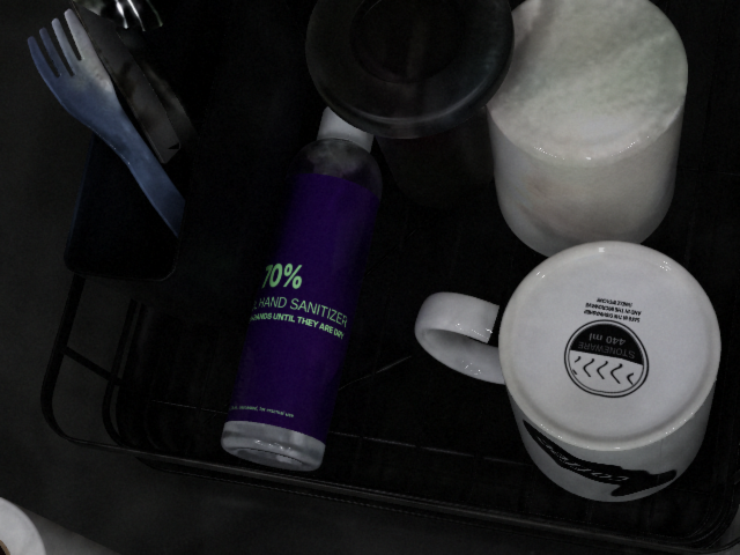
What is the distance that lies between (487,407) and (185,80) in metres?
0.216

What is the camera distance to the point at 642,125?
56.6 cm

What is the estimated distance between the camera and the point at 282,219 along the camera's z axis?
65.9 cm

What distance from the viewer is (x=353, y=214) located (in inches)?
25.82

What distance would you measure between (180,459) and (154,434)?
11.7 cm

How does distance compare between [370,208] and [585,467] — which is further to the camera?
[370,208]

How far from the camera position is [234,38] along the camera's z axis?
613mm

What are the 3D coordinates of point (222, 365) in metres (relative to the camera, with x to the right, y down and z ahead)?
(-0.075, 0.045, 0.718)

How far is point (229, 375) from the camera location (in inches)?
28.16

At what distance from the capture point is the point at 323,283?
2.107ft

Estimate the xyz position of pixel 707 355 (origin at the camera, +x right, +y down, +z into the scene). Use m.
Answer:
(0.129, 0.030, 0.540)

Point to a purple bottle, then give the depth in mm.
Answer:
(316, 312), 638 mm

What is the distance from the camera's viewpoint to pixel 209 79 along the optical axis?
703 mm

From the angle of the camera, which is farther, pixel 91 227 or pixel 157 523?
pixel 157 523

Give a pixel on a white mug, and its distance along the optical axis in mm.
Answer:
(634, 364), 544 mm

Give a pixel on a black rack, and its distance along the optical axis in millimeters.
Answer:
(146,452), 590 millimeters

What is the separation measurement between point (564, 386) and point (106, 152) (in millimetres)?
230

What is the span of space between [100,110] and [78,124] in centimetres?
19.4

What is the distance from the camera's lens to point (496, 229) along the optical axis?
71.9 cm

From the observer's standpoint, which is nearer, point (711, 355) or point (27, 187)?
point (711, 355)
